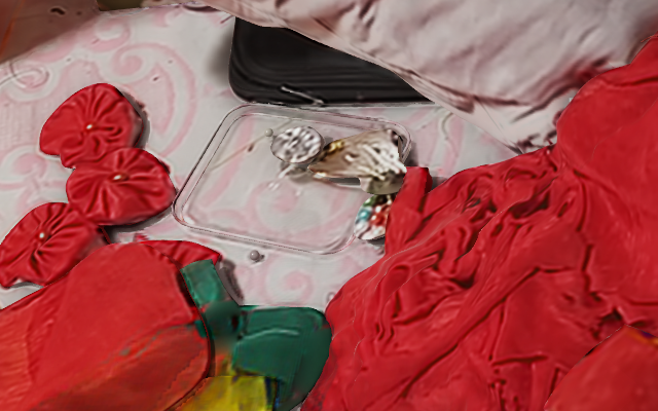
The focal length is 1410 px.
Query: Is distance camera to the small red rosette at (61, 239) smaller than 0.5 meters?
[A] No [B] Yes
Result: A
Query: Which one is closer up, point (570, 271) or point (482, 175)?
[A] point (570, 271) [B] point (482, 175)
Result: A
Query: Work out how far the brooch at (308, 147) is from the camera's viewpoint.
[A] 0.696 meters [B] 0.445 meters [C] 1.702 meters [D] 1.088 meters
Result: A
